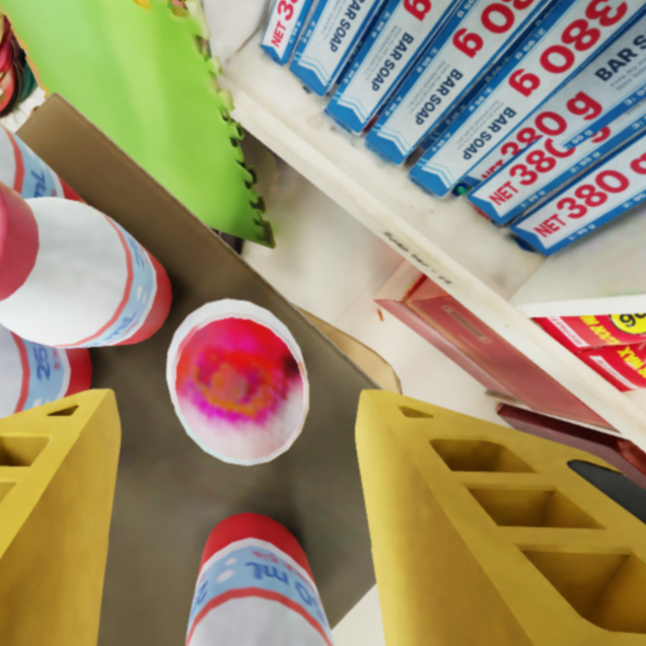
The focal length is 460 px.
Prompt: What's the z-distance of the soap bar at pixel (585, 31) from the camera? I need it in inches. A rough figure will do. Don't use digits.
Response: nineteen inches

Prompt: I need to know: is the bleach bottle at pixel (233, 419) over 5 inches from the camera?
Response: no

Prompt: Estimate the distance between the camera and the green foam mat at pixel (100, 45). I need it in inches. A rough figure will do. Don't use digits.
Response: twenty-five inches

